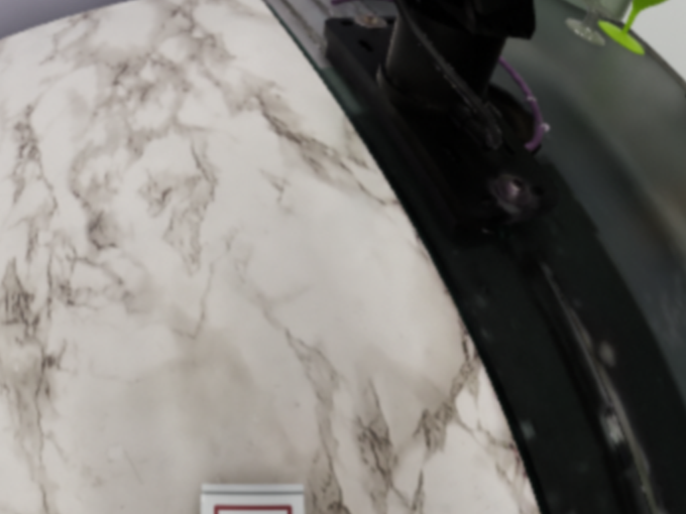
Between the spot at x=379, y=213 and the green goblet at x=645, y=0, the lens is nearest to the spot at x=379, y=213.
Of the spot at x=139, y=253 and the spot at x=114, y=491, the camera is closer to the spot at x=114, y=491.
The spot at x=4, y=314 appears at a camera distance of 7in.
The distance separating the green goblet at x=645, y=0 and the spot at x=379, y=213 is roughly 22in.
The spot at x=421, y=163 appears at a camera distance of 10in.
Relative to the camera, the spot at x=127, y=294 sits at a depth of 7in.
